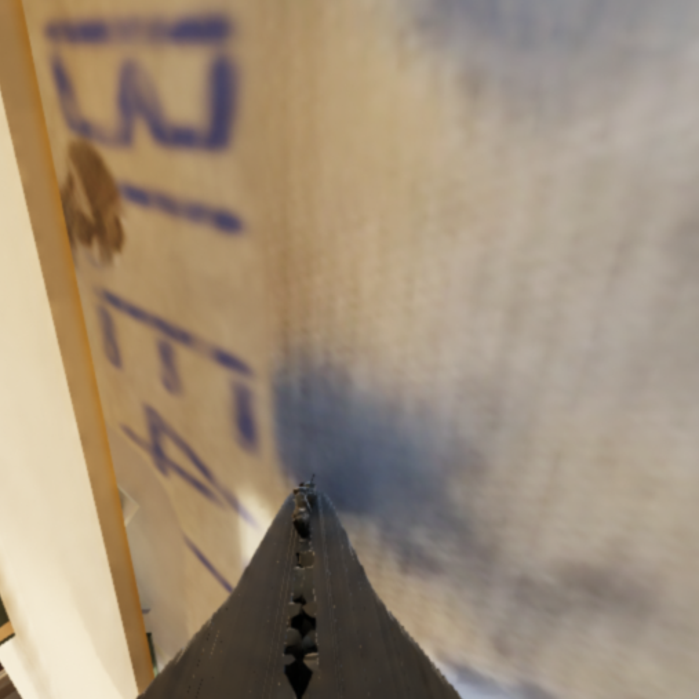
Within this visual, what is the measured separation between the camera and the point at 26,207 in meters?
0.043

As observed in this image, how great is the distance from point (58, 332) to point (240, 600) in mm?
35

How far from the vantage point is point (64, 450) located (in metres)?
0.060

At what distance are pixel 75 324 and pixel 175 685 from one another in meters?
0.034

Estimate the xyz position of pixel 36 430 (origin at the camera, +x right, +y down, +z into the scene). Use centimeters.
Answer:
(-4.1, 1.1, 6.7)

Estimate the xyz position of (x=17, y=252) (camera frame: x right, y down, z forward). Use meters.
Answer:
(-0.031, -0.009, 0.048)

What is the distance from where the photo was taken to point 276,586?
0.202 feet

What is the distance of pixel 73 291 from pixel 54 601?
0.093 m

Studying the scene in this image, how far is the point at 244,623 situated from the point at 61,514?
0.037 meters

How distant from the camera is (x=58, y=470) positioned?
66mm

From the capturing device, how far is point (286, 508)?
0.275ft

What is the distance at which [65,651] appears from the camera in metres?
0.124

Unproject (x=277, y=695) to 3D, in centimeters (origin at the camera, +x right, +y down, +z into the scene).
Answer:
(-0.6, 3.0, 4.5)

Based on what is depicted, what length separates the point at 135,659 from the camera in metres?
0.073

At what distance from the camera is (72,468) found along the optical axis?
0.060 meters

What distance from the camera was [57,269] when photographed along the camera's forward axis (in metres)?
0.046
